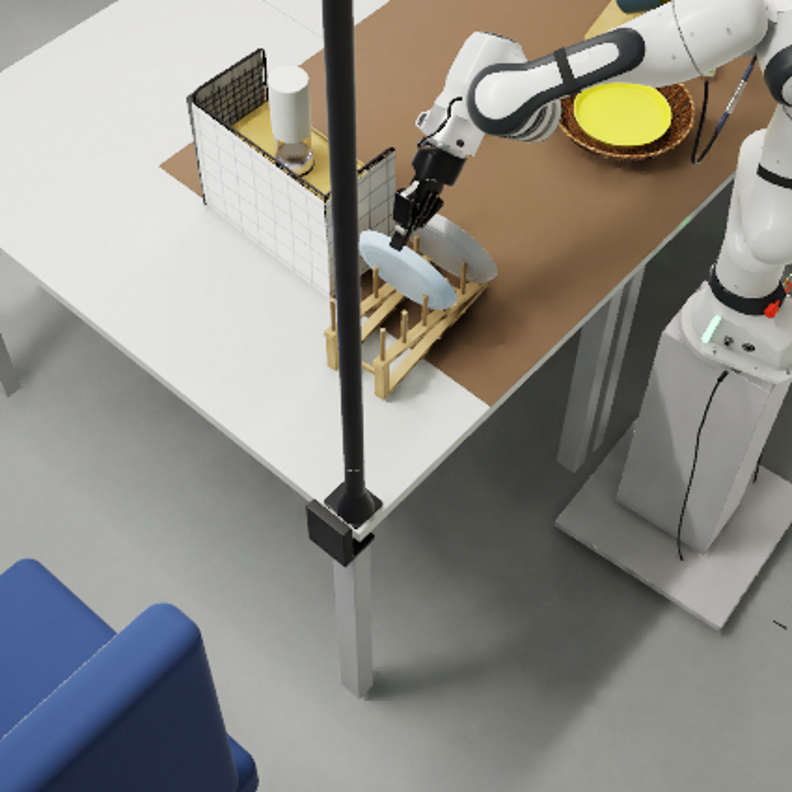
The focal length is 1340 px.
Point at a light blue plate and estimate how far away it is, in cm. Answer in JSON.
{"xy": [409, 276], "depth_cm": 211.3}
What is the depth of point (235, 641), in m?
2.716
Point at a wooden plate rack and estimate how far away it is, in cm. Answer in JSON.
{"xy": [384, 388], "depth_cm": 215.4}
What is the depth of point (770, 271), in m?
2.229
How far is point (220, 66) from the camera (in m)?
2.629
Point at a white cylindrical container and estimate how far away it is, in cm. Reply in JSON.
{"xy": [286, 88], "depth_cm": 210.6}
